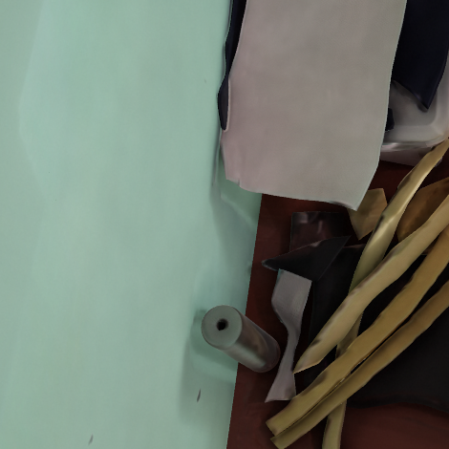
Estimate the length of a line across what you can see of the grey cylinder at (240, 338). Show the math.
Real span ≈ 4.0 cm
Opposite edges: (230, 357), (251, 320)
Span in the image = √((251 - 230)² + (357 - 320)²) = 43 px
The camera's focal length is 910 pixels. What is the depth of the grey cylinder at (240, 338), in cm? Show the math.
Depth = focal length × real span / span in the image = 910 × 4.0 / 43 = 84.7 cm
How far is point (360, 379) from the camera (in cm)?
87.4
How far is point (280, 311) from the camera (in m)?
0.940
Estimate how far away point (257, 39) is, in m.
0.868
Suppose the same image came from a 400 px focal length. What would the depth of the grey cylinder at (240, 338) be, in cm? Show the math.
Depth = focal length × real span / span in the image = 400 × 4.0 / 43 = 37.2 cm
